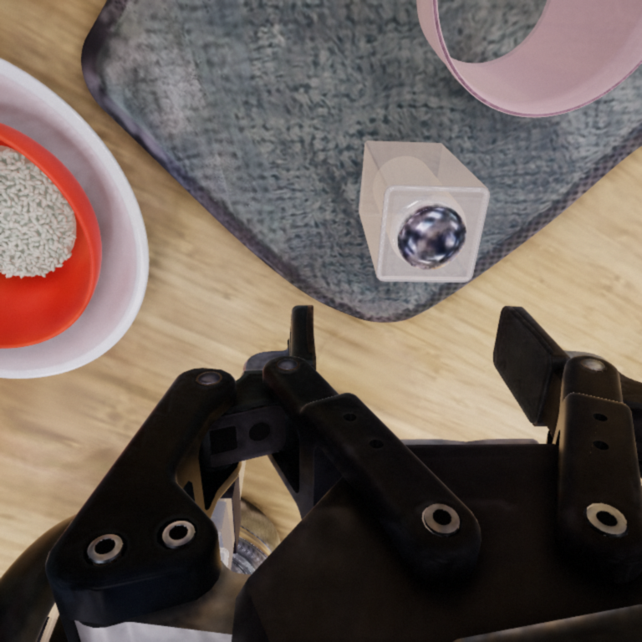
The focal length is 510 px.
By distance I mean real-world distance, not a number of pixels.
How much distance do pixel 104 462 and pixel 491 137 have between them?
12.91 inches

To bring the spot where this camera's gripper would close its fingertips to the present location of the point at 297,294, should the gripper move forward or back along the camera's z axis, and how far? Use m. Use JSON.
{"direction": "forward", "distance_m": 0.123}

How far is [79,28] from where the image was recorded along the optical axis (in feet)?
0.740

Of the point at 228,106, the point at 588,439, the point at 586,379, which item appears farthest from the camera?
the point at 228,106

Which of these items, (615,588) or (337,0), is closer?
(615,588)

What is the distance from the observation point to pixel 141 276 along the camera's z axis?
23.5 centimetres

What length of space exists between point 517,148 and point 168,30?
0.170m

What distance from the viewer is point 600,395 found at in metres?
0.111

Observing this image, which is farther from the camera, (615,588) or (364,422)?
(364,422)

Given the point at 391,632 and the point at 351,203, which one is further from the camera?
the point at 351,203

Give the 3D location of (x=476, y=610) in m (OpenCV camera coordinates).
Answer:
(0.021, 0.039, 0.068)

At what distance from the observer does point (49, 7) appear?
221 mm

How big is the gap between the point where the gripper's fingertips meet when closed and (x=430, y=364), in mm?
159

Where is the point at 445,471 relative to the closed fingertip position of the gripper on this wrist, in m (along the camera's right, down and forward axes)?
(-0.005, 0.026, -0.081)

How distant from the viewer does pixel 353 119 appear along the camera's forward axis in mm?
239

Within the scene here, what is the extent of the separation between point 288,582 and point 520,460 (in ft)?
0.163

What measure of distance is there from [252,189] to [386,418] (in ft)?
0.592

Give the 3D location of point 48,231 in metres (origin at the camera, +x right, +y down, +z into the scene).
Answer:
(-0.134, -0.044, 0.249)

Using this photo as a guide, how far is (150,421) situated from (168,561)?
0.113 feet

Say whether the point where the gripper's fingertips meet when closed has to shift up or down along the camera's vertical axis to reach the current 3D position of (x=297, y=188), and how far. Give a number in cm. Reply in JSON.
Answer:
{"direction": "up", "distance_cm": 6.9}

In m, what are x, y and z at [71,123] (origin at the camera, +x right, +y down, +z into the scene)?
(-0.099, -0.078, 0.200)

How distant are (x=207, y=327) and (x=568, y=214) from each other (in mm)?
215

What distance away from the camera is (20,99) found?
21.7cm

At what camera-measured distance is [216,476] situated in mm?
120

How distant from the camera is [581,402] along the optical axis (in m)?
0.102

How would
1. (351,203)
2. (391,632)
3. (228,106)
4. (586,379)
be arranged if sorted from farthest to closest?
(351,203), (228,106), (586,379), (391,632)

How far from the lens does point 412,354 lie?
0.321 meters
